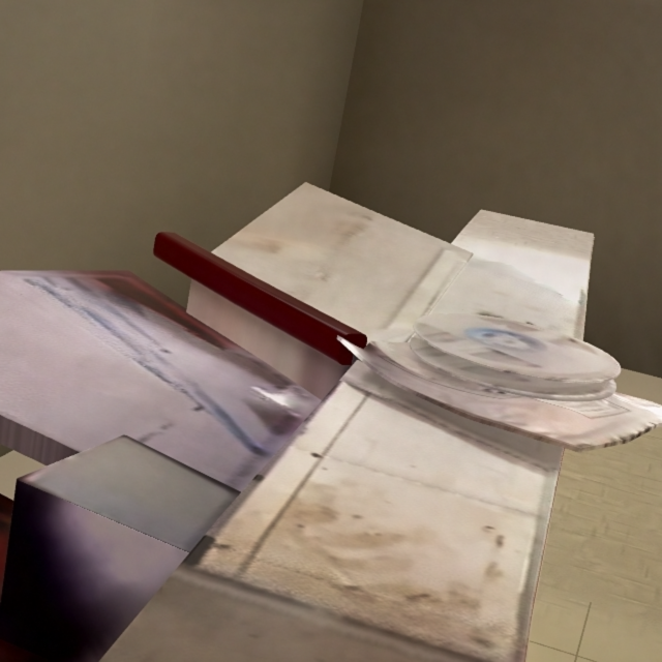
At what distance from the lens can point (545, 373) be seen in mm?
914

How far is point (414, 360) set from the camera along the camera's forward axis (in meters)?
0.982

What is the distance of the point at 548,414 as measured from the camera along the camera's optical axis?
2.825 ft

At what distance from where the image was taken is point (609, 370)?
956 mm

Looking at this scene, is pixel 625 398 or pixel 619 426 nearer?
pixel 619 426

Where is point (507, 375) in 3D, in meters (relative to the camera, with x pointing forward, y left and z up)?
(0.944, -0.133, -0.034)

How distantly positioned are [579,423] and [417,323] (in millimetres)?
181

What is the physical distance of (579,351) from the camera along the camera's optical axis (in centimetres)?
99.9

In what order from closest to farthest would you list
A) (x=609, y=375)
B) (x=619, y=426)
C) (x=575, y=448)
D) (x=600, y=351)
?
(x=575, y=448)
(x=619, y=426)
(x=609, y=375)
(x=600, y=351)

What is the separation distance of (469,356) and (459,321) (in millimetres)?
104

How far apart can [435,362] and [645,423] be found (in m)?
0.159

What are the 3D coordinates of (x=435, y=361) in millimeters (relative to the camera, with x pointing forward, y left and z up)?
(947, -79, -23)

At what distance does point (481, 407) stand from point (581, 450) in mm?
90

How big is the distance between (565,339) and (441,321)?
4.14 inches

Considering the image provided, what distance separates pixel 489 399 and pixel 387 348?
13.7 centimetres

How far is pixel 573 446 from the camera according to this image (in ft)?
2.622

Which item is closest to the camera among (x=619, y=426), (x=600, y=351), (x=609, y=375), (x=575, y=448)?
(x=575, y=448)

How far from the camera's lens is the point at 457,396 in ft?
2.903

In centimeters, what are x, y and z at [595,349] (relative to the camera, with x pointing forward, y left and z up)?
(101.5, -21.4, -1.5)

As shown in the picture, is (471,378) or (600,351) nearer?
(471,378)

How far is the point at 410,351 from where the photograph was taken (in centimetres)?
100.7

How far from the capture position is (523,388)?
92.0 centimetres
